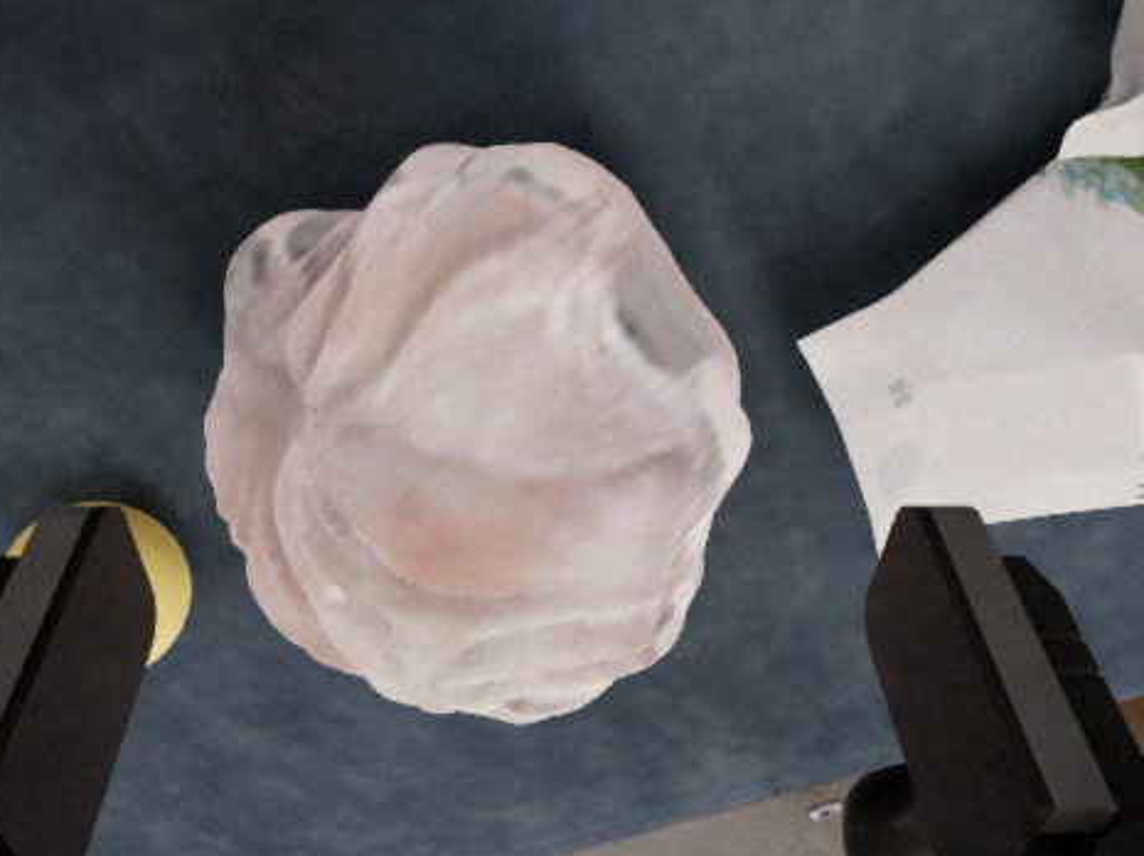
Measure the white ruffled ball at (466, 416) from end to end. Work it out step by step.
Physical span ≈ 10.0 cm
Opposite edges: (367, 207), (599, 695)
Apparent span = sqrt((599 - 367)^2 + (695 - 207)^2) = 540 px
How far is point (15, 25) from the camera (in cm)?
20.5
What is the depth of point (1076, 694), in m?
0.095
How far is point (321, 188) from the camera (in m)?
0.229
